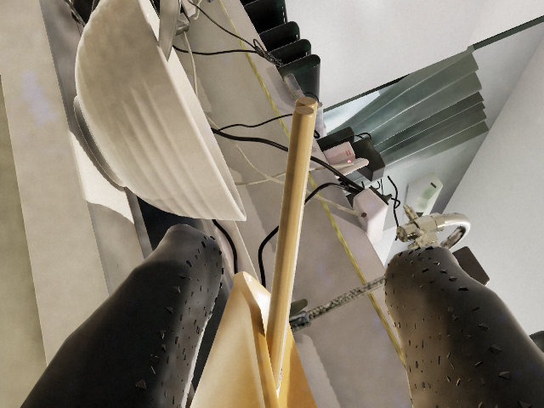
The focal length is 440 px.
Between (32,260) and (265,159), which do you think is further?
(265,159)

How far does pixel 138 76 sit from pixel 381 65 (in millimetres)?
1781

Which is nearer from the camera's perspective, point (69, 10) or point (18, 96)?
point (18, 96)

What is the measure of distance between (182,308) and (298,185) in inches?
2.00

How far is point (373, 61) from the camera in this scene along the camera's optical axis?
1798 mm

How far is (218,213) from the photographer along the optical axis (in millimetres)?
263

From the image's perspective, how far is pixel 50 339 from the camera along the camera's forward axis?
19.7 centimetres

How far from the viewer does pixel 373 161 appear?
88.0 centimetres

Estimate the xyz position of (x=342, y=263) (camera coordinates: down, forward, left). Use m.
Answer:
(0.111, 0.818, -0.130)

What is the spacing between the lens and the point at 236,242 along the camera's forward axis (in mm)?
840

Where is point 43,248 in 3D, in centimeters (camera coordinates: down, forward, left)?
(2.2, 21.6, 11.1)

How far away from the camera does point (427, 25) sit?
1734 millimetres

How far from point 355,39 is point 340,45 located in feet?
0.205

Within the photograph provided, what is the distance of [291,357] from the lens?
0.301m

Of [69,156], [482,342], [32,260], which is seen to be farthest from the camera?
[69,156]

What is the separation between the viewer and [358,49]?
169.8 centimetres

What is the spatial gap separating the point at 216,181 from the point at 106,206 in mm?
67

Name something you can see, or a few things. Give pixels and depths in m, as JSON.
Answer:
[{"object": "chopsticks", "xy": [299, 168], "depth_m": 0.107}, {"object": "black cable", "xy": [269, 238], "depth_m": 0.730}, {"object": "white electrical box", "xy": [370, 204], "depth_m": 0.781}, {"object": "white bowl", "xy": [113, 109], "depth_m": 0.224}]
